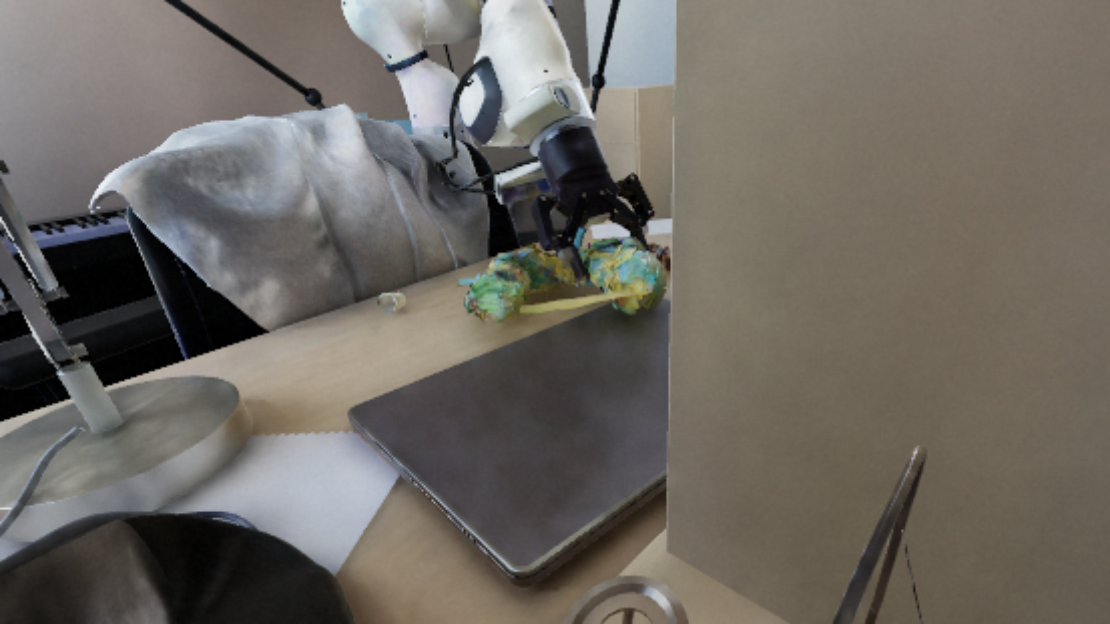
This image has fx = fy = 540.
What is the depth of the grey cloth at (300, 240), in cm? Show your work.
True size ~ 25.3 cm
Edges: (258, 116), (324, 312)
Size in the image = sqrt((324 - 258)**2 + (312 - 116)**2) = 207 px
Depth = focal length * true size / size in the image = 540 * 25.3 / 207 = 66.0 cm
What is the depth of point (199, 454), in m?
0.389
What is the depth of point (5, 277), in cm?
33.0
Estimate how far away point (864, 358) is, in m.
0.178
